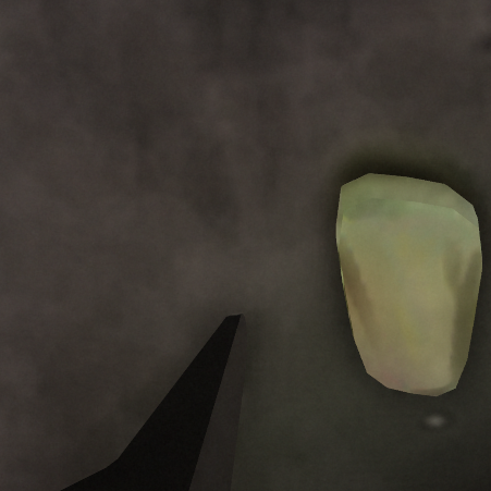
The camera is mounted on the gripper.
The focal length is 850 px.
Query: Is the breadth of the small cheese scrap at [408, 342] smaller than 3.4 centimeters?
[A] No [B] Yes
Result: B
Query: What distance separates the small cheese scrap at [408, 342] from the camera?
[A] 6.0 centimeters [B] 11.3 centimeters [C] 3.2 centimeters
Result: B
